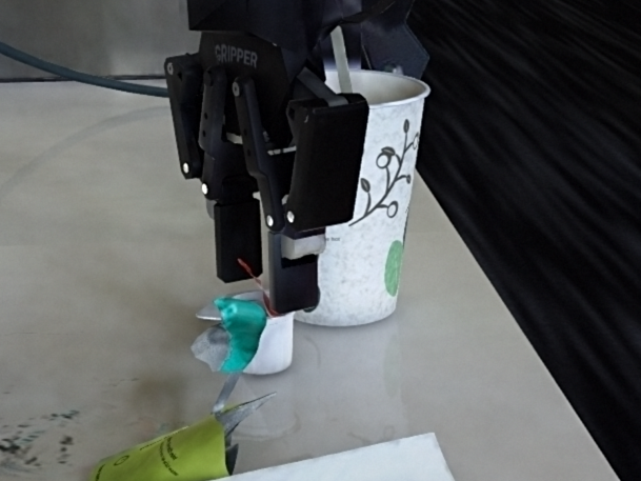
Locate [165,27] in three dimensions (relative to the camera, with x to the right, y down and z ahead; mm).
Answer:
(-132, -181, 1304)

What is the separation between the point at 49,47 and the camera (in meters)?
1.298

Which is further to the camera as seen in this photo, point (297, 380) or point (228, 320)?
point (297, 380)

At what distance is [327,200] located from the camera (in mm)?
633

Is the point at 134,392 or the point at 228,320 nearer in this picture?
the point at 228,320

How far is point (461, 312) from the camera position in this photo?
30.68 inches

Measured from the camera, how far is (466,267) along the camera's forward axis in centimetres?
84.5

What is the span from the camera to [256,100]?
647mm

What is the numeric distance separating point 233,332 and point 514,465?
124 mm

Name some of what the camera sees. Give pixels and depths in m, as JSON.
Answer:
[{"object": "lime green wrapper", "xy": [171, 469], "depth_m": 0.567}]

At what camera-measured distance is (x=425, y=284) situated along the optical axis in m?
0.818

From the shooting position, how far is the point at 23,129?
1145 mm

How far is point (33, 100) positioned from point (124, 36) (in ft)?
0.357

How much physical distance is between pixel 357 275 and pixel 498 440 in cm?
14.1

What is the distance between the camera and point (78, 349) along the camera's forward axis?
73.0 cm

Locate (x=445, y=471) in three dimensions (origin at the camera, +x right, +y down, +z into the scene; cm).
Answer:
(4.7, 8.6, 57.8)

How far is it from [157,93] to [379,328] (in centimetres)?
52.5
